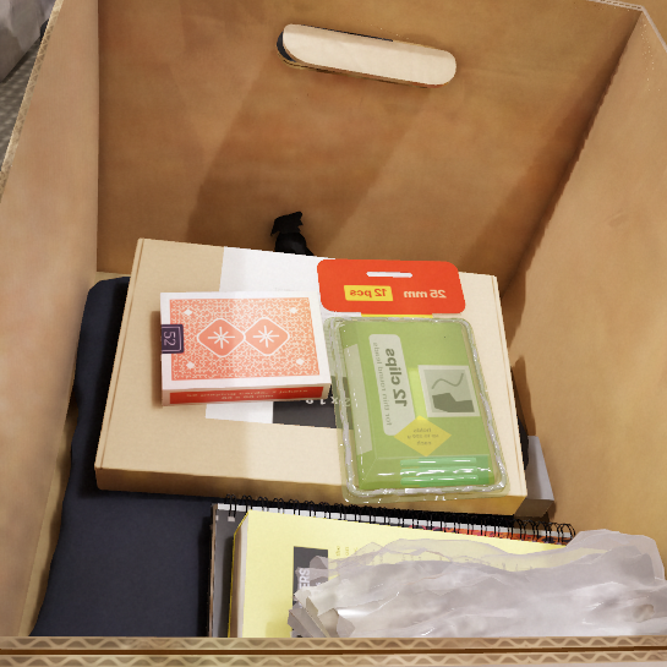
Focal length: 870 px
To fit around the green pack located at (395, 427), the fingers should spread 9 cm.
The camera is separated from the green pack located at (395, 427) by 48 cm.
From where the picture was taken, the spiral notebook located at (223, 521) is about 44 cm away.
